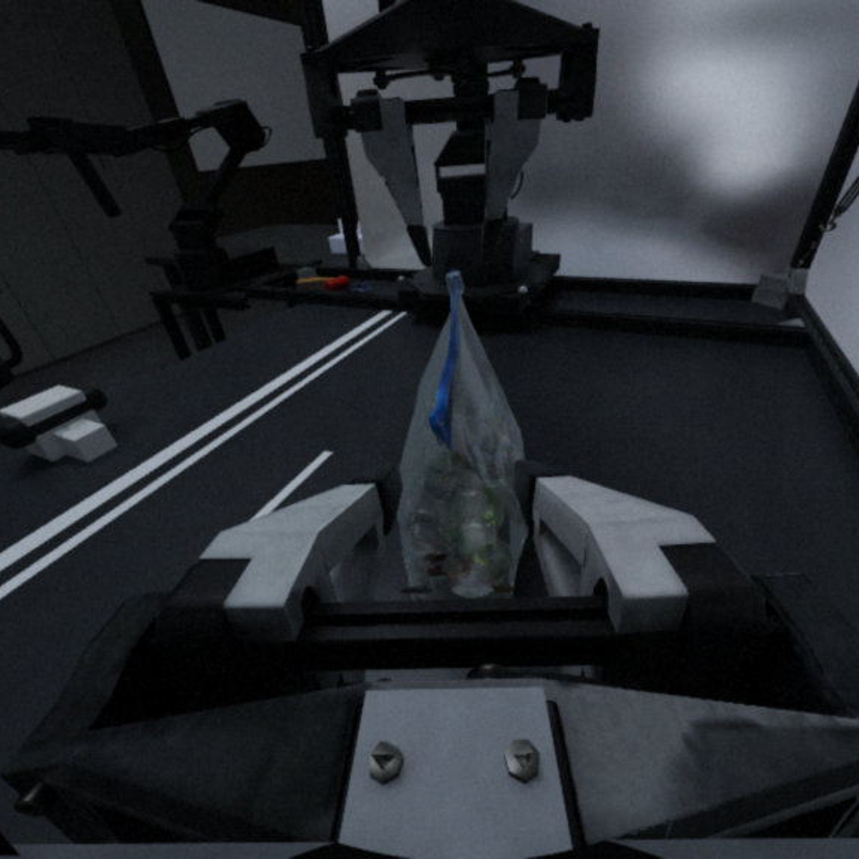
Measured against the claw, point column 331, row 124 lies left.
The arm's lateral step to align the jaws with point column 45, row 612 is ten inches left.
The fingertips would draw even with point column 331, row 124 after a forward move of five inches.
